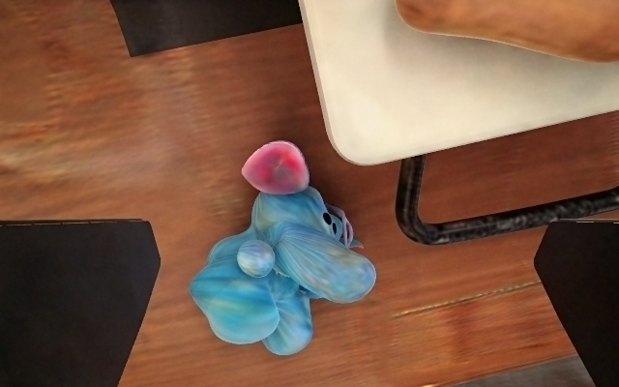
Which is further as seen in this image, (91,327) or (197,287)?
(197,287)

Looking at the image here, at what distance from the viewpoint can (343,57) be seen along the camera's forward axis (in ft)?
0.340

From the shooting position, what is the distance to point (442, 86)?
10.6 cm

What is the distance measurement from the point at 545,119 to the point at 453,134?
0.83 inches

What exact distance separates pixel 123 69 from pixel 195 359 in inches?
5.34

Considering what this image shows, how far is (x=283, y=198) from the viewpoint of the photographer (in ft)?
0.620

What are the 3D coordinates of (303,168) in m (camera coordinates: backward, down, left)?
(-0.183, -0.009, 0.002)

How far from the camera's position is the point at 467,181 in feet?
0.711

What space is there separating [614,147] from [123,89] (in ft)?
0.708

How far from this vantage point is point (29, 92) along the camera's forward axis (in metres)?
0.198

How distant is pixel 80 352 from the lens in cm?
6.5

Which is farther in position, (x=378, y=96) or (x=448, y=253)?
(x=448, y=253)

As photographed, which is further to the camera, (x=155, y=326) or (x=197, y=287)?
(x=155, y=326)

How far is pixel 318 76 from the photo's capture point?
105mm

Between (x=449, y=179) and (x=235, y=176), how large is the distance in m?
0.095

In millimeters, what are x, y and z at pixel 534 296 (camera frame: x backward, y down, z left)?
(-232, 49, -108)

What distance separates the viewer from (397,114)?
0.351ft

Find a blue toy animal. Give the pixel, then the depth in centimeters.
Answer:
[288,254], 17.9 centimeters
